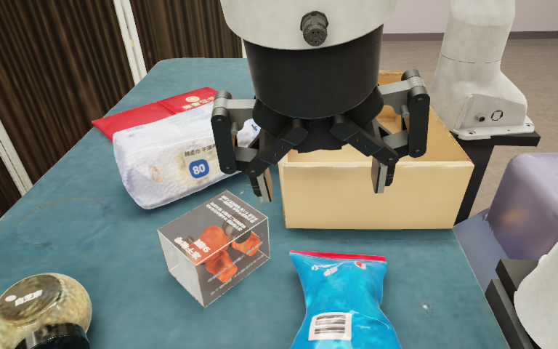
the clear box seen at column 205, row 247 span across - 0.14 m
the clear box seen at column 205, row 247 depth (from camera) - 0.42 m
